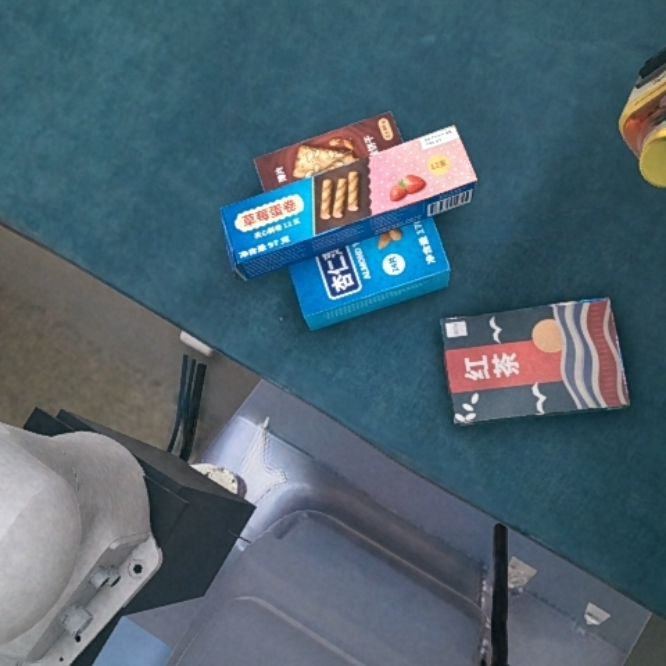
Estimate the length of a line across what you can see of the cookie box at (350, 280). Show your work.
Physical span ≈ 13.2 cm
Endpoints: (298, 298), (443, 250)
Span in the image = √((443 - 298)² + (298 - 250)²) = 153 px
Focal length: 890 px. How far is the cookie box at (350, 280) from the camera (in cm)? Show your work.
Distance = focal length × physical span / span in the image = 890 × 13.2 / 153 = 76.8 cm
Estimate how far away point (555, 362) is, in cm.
76.7
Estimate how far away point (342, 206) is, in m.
0.742
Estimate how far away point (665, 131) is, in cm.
51.5
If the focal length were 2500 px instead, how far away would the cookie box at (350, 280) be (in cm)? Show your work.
Distance = focal length × physical span / span in the image = 2500 × 13.2 / 153 = 215.7 cm
